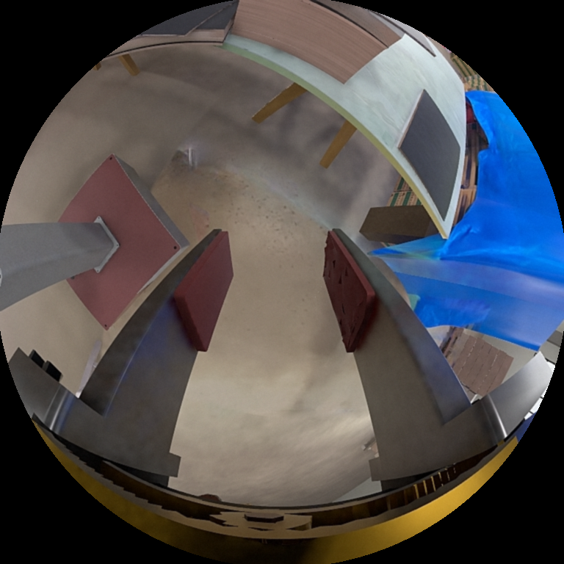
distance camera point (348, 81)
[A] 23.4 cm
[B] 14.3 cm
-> [A]
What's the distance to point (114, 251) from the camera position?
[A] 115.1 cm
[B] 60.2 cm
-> [B]
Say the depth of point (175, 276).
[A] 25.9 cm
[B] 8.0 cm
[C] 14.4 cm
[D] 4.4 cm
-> [D]
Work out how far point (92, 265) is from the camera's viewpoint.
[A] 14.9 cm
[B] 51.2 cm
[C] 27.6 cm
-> [B]
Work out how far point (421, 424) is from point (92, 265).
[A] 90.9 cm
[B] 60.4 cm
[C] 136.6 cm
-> [A]
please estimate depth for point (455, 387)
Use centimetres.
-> 1.8 cm
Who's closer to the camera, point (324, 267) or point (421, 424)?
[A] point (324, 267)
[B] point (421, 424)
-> [B]
